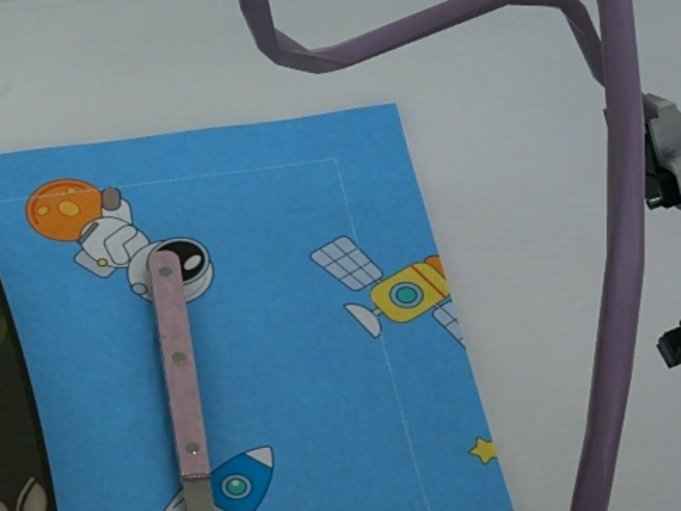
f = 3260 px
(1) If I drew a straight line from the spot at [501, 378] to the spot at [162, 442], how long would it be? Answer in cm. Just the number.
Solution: 14
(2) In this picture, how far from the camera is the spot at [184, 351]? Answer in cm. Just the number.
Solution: 128
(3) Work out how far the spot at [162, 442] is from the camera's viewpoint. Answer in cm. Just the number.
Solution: 126
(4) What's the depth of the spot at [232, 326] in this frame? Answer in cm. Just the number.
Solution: 130
